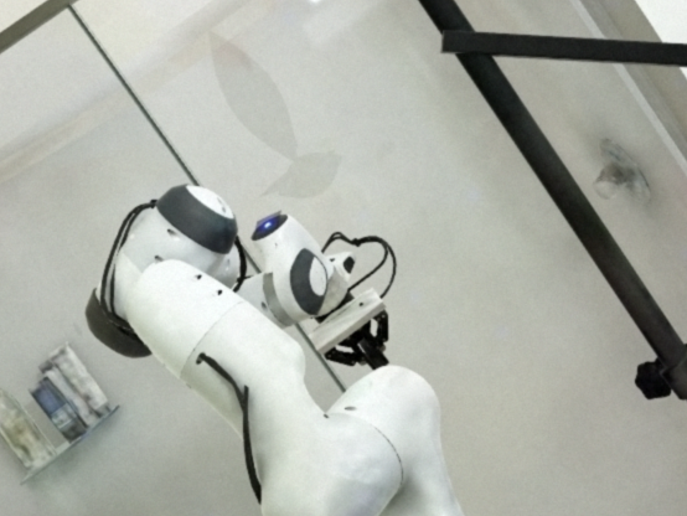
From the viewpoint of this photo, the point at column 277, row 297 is 145.4 cm away.
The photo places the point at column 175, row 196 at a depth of 108.5 cm.
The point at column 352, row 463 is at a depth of 92.0 cm.
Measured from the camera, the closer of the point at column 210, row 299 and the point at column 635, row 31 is the point at column 210, row 299.
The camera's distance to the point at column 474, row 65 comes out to 90.4 cm.
